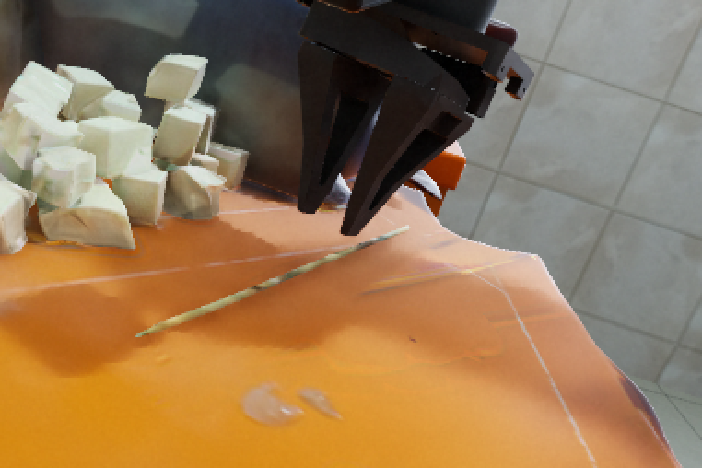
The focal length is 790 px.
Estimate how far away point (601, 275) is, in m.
2.109
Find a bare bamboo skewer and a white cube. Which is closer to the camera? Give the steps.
Bare bamboo skewer: pixel (238, 297), depth ≈ 33.8 cm
White cube: pixel (146, 196), depth ≈ 38.2 cm
Compare the depths: 33.8 < 38.2
Closer to the camera: bare bamboo skewer
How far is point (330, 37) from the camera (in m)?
0.341
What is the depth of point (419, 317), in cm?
38.2
